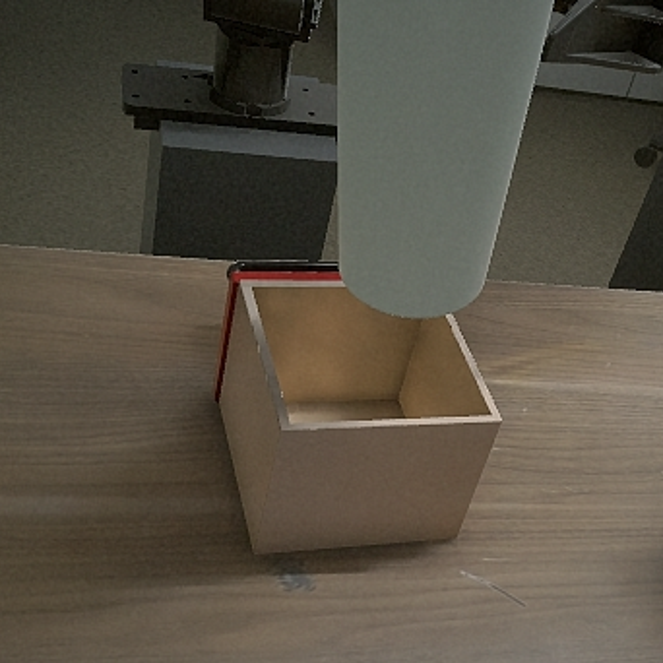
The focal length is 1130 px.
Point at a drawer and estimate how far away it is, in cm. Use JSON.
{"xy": [357, 396], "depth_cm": 67.4}
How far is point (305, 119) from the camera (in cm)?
91.0
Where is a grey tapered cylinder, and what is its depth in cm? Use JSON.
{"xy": [437, 121], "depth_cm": 44.5}
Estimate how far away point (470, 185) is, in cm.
47.3
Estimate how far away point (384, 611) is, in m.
0.57
